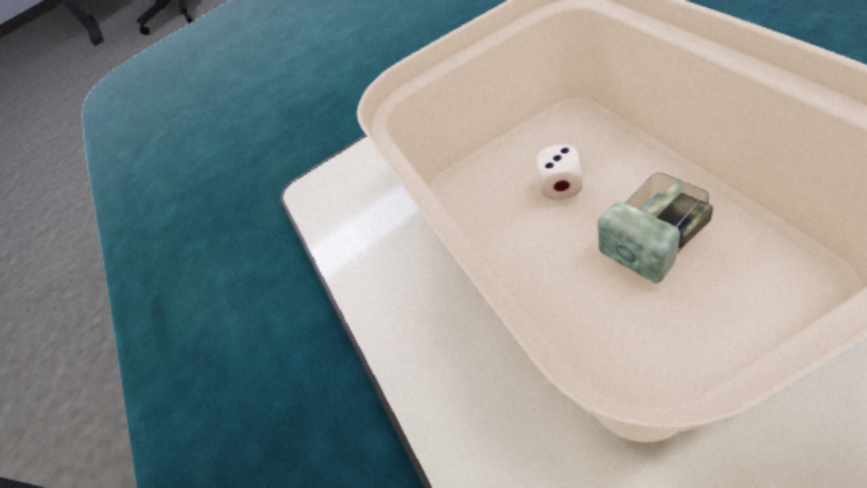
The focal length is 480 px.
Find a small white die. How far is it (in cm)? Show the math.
Location: (557, 166)
Endpoints: (555, 145), (563, 198)
Apparent size = √((563 − 555)² + (198 − 145)²) = 54 px
Physical size ≈ 2.3 cm
Depth = focal length × physical size ÷ apparent size = 480 × 2.3 ÷ 54 = 20.4 cm
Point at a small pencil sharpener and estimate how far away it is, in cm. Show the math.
Location: (626, 225)
Endpoints: (597, 221), (675, 260)
Apparent size = √((675 − 597)² + (260 − 221)²) = 87 px
Physical size ≈ 3.0 cm
Depth = focal length × physical size ÷ apparent size = 480 × 3.0 ÷ 87 = 16.6 cm
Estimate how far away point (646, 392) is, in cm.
15.1
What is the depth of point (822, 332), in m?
0.10
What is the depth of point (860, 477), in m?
0.12
